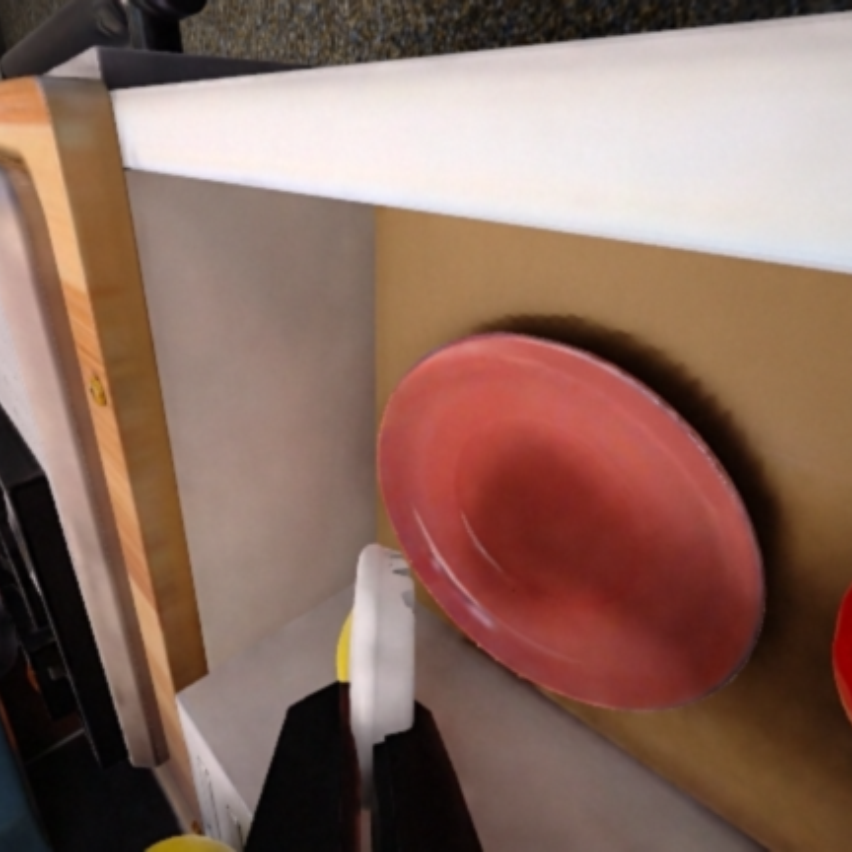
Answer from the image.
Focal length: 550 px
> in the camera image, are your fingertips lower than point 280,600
Yep
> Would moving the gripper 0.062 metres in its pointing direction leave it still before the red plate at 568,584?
Nope
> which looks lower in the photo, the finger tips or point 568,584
The finger tips
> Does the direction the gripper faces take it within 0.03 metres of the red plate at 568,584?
Nope
